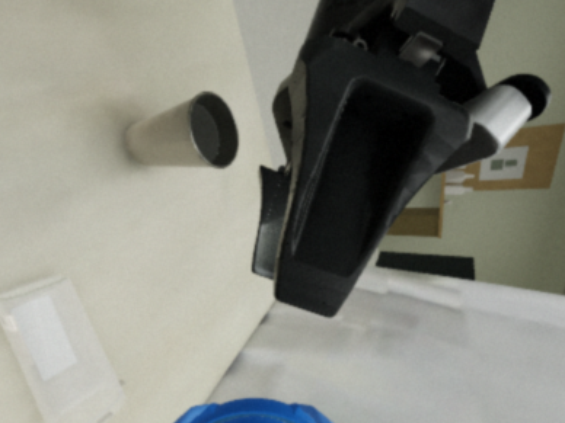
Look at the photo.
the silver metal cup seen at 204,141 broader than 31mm Yes.
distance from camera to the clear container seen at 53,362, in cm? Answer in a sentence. The clear container seen at 53,362 sits 28.4cm from the camera.
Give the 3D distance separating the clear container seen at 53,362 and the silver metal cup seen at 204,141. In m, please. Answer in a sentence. distance from the clear container seen at 53,362 to the silver metal cup seen at 204,141 is roughly 0.304m
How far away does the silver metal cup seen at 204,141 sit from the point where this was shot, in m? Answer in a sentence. The silver metal cup seen at 204,141 has a depth from the camera of 0.379m.
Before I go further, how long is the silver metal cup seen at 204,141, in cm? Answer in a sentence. Lengthwise, the silver metal cup seen at 204,141 comes in at around 15.4cm.
